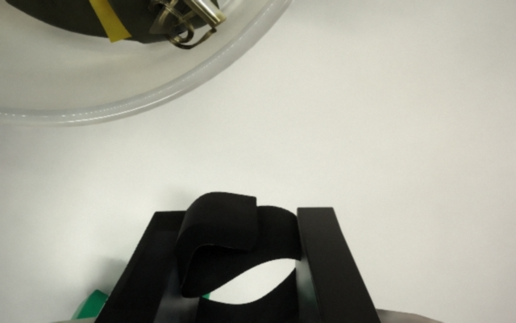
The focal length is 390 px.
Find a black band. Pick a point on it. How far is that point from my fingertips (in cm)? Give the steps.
Where the fingertips would meet: at (245, 250), depth ≈ 7.8 cm
Black band: at (209, 235), depth ≈ 5.9 cm
Forward = object depth − fingertip depth = 5.9 − 7.8 = -1.9 cm
Right of the fingertips ≈ -0.5 cm
Down from the fingertips ≈ -0.7 cm
Distance = √(forward² + right² + down²) = √((-1.9)² + (-0.5)² + (-0.7)²) = 2.1 cm
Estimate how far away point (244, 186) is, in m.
0.164
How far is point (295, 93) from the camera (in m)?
0.150
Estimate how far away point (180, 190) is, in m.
0.165
